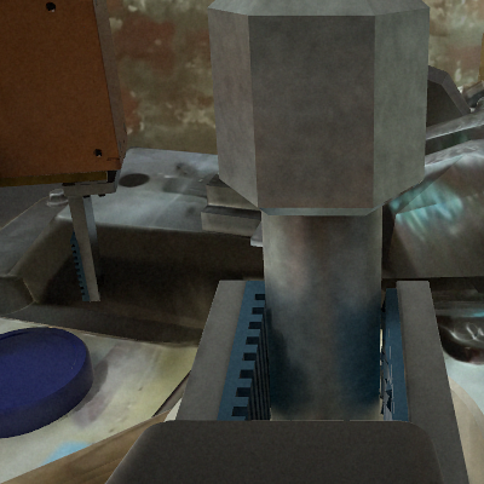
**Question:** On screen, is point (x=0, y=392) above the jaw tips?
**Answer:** No

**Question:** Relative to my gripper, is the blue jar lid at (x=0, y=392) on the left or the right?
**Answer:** Left

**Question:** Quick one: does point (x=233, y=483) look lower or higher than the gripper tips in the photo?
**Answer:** Lower

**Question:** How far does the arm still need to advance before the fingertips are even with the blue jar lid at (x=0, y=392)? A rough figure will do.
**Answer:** 21cm

